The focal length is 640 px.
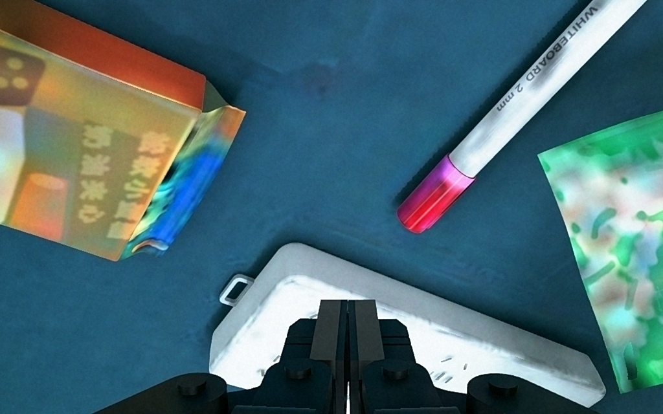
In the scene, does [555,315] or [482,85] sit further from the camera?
[555,315]

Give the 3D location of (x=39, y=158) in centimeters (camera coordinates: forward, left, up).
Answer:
(23.5, 10.8, 1.8)

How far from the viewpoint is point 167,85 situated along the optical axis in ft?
0.752

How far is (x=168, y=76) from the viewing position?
0.767ft

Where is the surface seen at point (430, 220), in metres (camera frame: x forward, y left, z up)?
(0.290, -0.045, -0.006)

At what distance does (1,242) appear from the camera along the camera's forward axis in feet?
0.969

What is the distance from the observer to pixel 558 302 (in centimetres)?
36.3

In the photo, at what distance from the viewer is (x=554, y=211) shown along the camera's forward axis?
0.315 meters

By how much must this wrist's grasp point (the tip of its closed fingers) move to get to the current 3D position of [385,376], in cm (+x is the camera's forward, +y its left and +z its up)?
(-4.0, -0.6, 0.4)

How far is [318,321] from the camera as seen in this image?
0.141m

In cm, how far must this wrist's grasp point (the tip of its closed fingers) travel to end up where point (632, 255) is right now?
11.9

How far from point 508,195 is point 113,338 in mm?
223

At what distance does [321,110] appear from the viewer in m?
0.264

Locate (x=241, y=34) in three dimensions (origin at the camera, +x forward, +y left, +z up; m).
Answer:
(0.239, 0.034, 0.065)

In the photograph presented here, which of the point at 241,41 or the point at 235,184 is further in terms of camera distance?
the point at 235,184

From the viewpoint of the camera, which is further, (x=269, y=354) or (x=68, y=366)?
(x=68, y=366)

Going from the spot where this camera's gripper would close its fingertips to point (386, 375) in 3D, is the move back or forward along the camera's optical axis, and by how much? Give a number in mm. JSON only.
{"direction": "back", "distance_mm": 41}

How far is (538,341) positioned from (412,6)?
0.224 metres

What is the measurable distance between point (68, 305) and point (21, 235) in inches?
1.99

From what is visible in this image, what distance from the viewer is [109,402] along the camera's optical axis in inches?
15.21

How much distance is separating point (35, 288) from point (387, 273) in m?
0.178

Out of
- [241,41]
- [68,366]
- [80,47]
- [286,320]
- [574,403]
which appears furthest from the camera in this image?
[68,366]

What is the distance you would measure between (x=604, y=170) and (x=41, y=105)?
19.7cm

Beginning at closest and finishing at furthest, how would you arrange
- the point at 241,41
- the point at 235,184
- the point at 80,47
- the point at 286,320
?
the point at 80,47 → the point at 241,41 → the point at 235,184 → the point at 286,320

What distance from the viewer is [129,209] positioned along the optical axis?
25.5 cm

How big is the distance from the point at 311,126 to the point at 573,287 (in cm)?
18.6

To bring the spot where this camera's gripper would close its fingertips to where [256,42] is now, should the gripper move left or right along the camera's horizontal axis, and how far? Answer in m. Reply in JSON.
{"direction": "left", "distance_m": 0.032}
